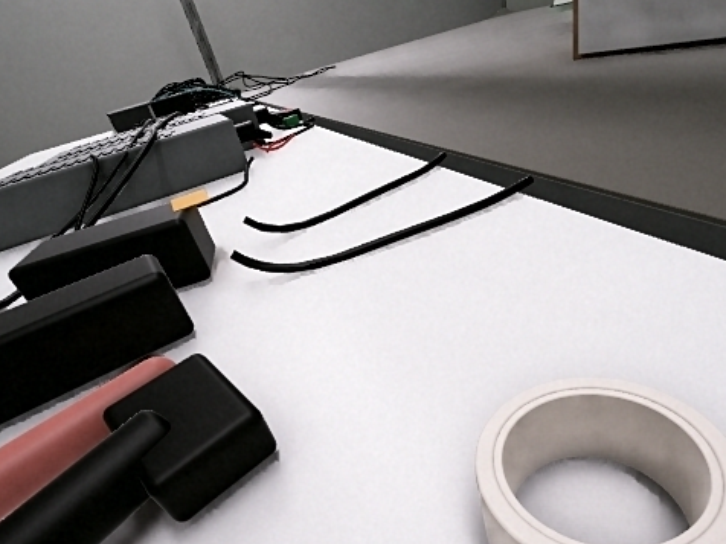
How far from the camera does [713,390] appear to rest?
10.1 cm

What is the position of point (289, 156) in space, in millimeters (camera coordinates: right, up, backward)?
(-73, 114, -502)

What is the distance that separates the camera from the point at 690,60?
0.398 m

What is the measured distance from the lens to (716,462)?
0.214 feet

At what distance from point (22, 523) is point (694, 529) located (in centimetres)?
12.2

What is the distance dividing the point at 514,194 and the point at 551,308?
0.113 metres

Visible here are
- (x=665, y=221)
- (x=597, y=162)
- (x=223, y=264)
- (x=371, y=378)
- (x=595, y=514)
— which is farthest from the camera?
(x=223, y=264)

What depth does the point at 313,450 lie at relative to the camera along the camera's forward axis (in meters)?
0.118

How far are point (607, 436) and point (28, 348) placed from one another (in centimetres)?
18.6

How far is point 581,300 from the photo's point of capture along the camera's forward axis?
146mm

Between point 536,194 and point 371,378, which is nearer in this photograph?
point 371,378

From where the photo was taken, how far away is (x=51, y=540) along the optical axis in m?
0.090

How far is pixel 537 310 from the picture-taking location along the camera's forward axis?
5.84 inches

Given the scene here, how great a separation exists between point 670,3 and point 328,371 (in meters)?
0.496

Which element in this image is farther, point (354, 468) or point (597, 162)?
point (597, 162)

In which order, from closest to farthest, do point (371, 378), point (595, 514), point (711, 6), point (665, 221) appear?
point (595, 514)
point (371, 378)
point (665, 221)
point (711, 6)

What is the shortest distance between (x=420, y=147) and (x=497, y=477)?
1.124ft

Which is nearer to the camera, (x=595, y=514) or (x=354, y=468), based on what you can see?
(x=595, y=514)

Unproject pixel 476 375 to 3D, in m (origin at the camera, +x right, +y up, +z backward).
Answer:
(0.034, -0.031, -0.128)

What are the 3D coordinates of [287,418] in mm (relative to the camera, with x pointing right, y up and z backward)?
(-22, -44, -133)

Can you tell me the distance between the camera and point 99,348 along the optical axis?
17.8 cm

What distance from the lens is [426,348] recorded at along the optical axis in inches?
5.73

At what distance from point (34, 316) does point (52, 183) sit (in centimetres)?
31.2
